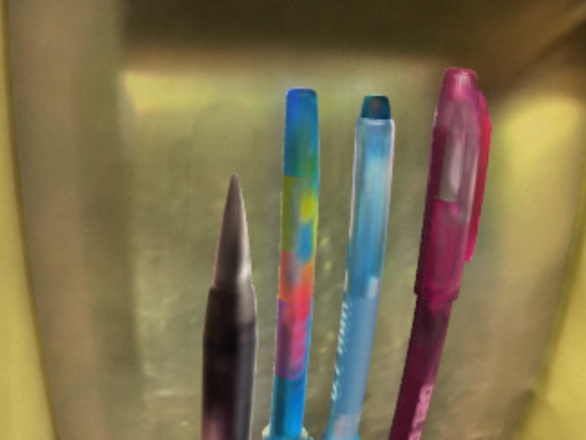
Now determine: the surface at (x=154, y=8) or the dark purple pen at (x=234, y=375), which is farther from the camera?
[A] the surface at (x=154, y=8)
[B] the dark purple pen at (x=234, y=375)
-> [A] the surface at (x=154, y=8)
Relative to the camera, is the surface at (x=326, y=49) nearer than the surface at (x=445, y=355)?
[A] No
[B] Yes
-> [B] Yes
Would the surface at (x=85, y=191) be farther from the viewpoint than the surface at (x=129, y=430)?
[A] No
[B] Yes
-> [A] No
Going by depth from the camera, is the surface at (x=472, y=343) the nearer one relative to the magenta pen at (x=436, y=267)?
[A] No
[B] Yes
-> [A] No
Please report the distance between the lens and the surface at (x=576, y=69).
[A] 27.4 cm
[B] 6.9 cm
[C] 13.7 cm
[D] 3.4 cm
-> [C] 13.7 cm
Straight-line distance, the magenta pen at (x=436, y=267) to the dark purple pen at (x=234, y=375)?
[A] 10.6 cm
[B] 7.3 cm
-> [B] 7.3 cm
